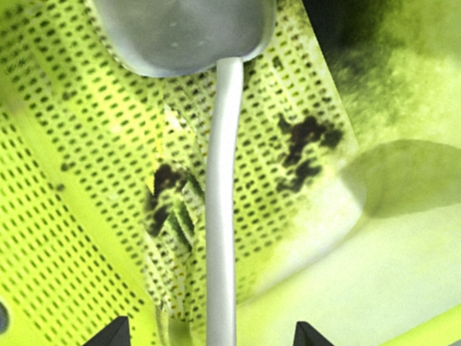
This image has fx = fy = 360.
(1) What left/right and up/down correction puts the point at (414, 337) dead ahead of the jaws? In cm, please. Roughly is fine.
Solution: 8 cm right and 2 cm down should do it.
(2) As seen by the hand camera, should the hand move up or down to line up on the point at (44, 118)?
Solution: Direction: up.
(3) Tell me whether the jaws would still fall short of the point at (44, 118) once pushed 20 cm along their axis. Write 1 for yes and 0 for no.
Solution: 0
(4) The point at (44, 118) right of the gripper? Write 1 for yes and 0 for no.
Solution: 0
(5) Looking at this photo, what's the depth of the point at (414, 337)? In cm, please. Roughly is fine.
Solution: 14 cm, roughly.
